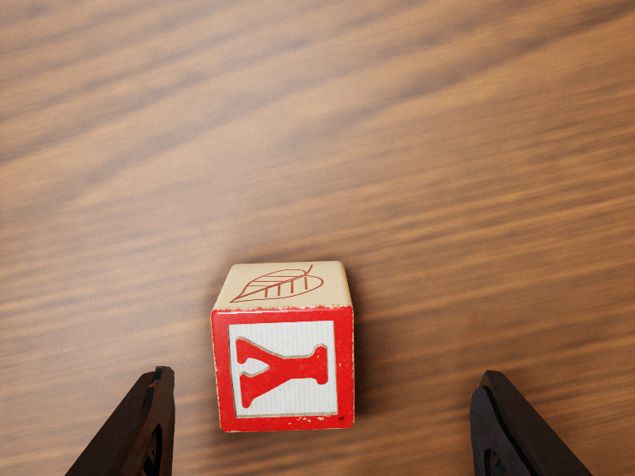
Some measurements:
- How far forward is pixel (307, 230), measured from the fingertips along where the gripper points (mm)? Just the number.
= 36
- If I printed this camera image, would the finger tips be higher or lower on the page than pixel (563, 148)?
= lower
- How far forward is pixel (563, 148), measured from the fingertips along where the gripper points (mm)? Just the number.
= 45
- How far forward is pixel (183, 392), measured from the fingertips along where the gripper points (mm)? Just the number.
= 16
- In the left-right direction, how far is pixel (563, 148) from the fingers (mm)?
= right 60
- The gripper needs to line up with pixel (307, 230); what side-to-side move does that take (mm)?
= left 4
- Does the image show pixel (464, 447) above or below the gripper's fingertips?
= below
